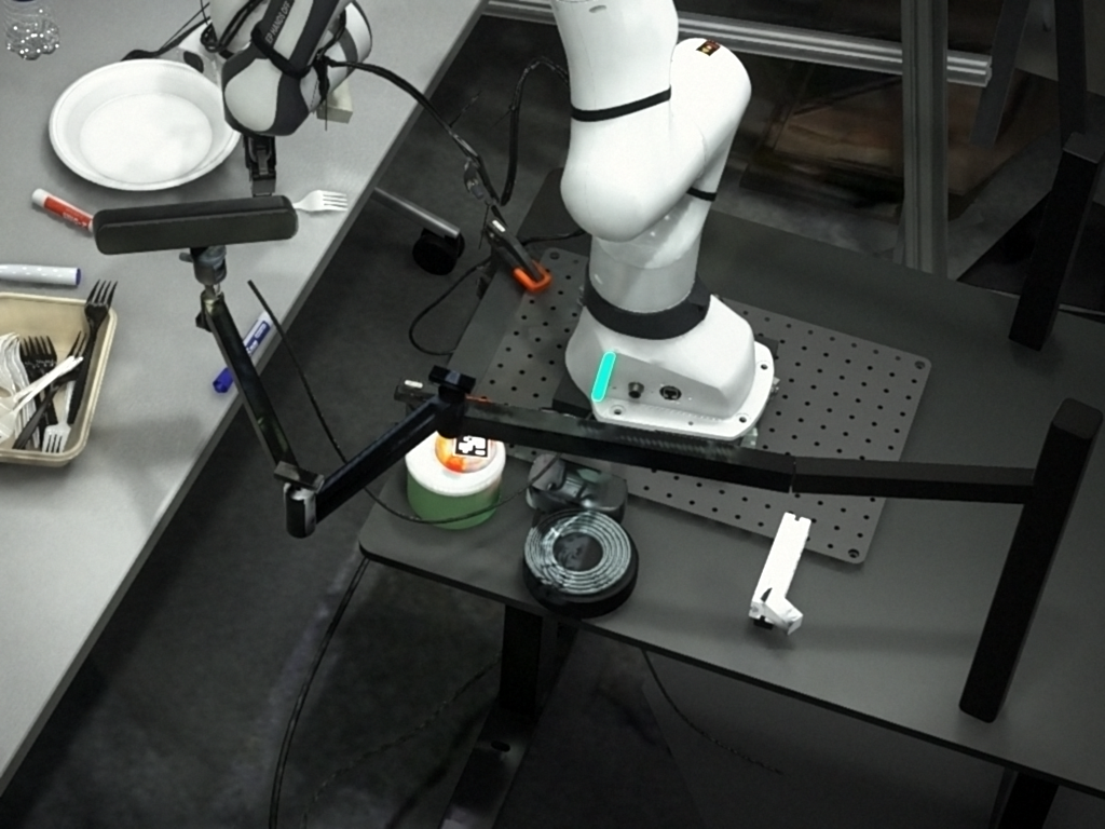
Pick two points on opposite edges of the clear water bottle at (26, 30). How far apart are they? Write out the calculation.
Actual size ≈ 6.6 cm
Opposite edges: (3, 30), (59, 30)
Size in the image = 59 − 3 = 56 px
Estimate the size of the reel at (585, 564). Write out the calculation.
Actual size ≈ 11.9 cm
Opposite edges: (523, 557), (638, 570)
Size in the image = √((638 − 523)² + (570 − 557)²) = 116 px
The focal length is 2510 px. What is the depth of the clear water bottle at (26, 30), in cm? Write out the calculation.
Distance = focal length × actual size ÷ size in the image = 2510 × 6.6 ÷ 56 = 295.8 cm
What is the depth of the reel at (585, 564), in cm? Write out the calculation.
Distance = focal length × actual size ÷ size in the image = 2510 × 11.9 ÷ 116 = 257.5 cm
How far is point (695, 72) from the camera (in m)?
2.453
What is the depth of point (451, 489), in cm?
258.4
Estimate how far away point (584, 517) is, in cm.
261.0
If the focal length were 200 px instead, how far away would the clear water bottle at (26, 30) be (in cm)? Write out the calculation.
Distance = focal length × actual size ÷ size in the image = 200 × 6.6 ÷ 56 = 23.6 cm
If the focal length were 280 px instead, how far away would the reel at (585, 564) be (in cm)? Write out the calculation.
Distance = focal length × actual size ÷ size in the image = 280 × 11.9 ÷ 116 = 28.7 cm
